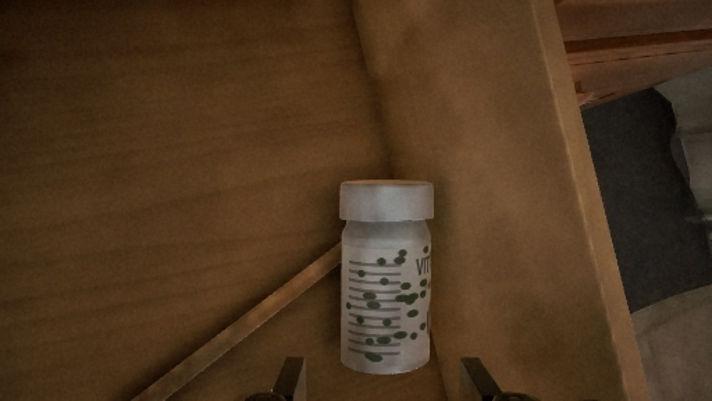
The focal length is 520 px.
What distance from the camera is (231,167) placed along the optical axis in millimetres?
229

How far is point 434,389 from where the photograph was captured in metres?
0.262

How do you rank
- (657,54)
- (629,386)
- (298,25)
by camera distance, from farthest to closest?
(657,54) → (298,25) → (629,386)

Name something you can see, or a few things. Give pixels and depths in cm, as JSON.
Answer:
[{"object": "white cylindrical container", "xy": [390, 280], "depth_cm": 21.1}]

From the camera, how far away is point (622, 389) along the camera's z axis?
0.170 m

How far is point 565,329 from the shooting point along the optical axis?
0.186 m

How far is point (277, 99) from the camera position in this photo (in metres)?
0.242

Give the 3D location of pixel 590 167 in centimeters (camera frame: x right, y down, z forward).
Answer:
(7.8, -1.1, 17.3)

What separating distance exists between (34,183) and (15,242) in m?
0.023

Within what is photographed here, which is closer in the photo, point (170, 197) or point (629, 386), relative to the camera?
point (629, 386)

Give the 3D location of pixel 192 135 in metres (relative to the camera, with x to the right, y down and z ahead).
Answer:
(-0.070, -0.028, 0.223)

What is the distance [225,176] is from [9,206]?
0.080 m

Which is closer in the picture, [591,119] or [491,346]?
[491,346]

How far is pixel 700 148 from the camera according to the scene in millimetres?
1363

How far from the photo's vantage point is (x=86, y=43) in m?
0.209

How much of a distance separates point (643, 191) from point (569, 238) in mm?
1306

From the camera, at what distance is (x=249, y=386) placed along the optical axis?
0.728 ft

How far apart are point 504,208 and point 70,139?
0.170 m
